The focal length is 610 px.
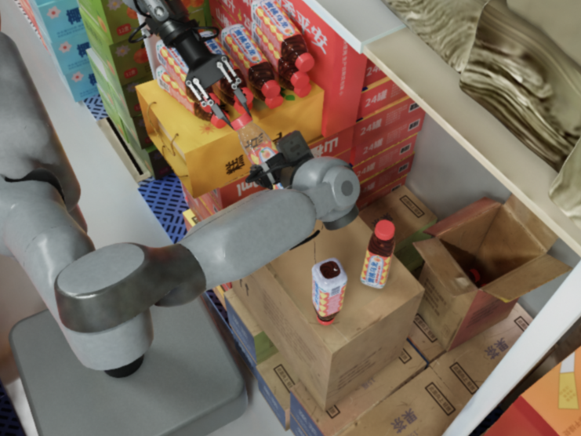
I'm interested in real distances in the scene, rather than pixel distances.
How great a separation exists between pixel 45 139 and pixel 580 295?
0.802 m

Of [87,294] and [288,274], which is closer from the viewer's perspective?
[87,294]

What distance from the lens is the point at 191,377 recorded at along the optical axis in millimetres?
1875

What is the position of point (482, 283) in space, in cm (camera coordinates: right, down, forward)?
(57.8, 19.7, 179.5)

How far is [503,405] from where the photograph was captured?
200.2cm

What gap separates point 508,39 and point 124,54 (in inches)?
70.90

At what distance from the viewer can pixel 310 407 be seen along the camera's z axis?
160.6cm

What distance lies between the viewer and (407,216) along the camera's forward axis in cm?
196.4

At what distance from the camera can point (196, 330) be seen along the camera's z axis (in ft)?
6.443

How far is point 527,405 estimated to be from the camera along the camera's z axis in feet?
4.073

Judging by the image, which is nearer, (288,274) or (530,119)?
(530,119)

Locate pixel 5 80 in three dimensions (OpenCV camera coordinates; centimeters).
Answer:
(-45.3, -21.9, 100.4)

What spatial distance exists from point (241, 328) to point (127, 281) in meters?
1.213

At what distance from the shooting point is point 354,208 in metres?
0.896

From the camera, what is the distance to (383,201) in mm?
1996

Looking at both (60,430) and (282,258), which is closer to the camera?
(282,258)

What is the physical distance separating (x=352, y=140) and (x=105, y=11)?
2.922ft

